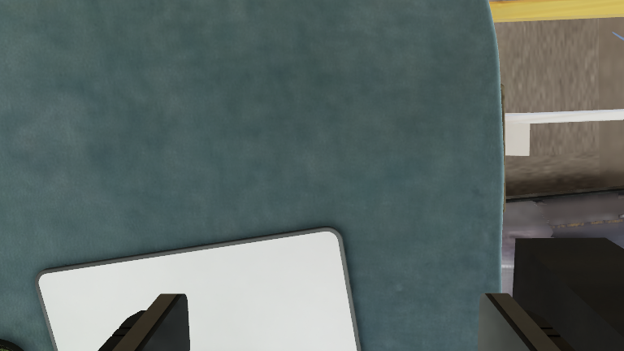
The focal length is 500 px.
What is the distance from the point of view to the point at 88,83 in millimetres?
453

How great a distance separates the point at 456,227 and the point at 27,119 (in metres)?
0.412

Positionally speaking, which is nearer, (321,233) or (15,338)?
(321,233)

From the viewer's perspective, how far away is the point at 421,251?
46.5 cm

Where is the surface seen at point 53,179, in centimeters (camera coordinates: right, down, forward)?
(-24.7, 0.4, 47.3)

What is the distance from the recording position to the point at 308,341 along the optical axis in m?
0.484

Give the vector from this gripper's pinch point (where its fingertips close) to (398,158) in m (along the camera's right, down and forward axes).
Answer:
(0.072, -0.058, 0.298)

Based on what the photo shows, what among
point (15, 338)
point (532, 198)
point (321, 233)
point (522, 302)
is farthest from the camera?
point (532, 198)

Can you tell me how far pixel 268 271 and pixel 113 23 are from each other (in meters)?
0.266

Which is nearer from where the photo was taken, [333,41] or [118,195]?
[333,41]

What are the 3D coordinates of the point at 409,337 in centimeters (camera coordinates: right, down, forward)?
(9.5, 15.8, 48.3)

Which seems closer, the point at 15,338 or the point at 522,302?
the point at 15,338

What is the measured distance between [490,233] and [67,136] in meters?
0.404

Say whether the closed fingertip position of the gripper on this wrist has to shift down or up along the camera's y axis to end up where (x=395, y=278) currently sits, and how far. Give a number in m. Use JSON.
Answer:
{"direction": "down", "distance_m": 0.055}

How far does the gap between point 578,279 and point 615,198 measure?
0.412 metres

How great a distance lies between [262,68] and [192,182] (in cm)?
12.5

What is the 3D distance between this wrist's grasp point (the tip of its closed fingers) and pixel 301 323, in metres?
0.344

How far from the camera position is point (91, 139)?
46.3 cm

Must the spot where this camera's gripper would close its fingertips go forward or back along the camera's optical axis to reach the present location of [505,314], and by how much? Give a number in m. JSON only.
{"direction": "back", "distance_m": 0.026}

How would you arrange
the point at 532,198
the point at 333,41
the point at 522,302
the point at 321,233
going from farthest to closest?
the point at 532,198
the point at 522,302
the point at 321,233
the point at 333,41

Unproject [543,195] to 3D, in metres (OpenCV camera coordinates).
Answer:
(0.471, 0.041, 1.011)

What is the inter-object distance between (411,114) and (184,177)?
21.7 cm

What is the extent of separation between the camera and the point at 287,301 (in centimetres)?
47.7

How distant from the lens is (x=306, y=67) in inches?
17.28

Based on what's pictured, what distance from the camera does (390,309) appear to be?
18.84 inches

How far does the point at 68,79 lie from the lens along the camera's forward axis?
45.3 centimetres

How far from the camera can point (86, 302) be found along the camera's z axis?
0.489 meters
